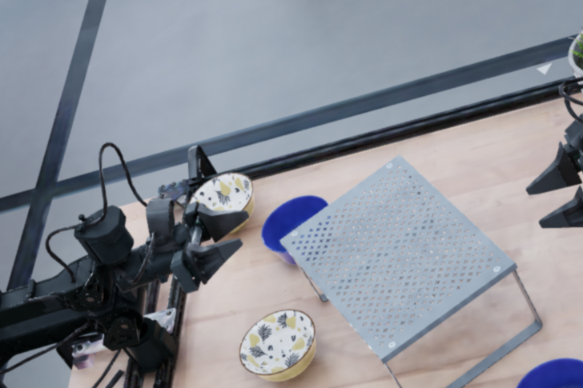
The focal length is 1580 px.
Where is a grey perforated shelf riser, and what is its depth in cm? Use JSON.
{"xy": [472, 288], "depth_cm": 207.2}
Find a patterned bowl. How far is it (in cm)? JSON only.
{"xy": [295, 340], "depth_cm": 232.7}
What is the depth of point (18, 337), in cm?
240.3
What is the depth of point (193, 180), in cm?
267.4
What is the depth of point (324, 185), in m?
2.56
